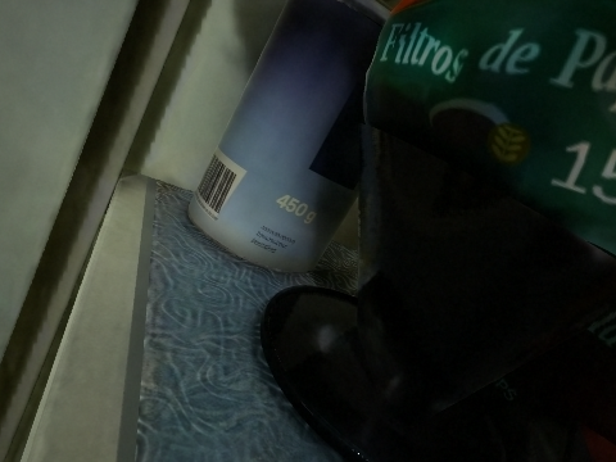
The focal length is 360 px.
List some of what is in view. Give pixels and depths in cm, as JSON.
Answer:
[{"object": "black container", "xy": [406, 348], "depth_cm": 11.0}]

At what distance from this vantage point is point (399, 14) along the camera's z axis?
95 millimetres

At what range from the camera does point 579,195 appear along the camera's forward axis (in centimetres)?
7.1

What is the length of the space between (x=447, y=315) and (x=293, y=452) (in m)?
0.056

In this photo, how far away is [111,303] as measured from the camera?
117 millimetres

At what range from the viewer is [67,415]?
81mm

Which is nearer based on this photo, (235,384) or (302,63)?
(235,384)

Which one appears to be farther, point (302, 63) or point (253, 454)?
point (302, 63)

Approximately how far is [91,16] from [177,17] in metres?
0.044

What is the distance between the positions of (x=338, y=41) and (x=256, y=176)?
73 mm

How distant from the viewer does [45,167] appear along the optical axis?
17.0 cm

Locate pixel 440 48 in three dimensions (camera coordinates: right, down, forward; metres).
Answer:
(0.031, -0.043, 0.081)

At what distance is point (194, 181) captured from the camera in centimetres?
24.7

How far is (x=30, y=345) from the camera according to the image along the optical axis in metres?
0.234

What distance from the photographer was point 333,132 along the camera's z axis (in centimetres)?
17.0

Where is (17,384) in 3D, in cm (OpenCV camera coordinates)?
(-18.3, 9.7, 24.3)

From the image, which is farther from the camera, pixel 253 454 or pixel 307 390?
pixel 307 390

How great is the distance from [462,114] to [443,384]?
81 mm
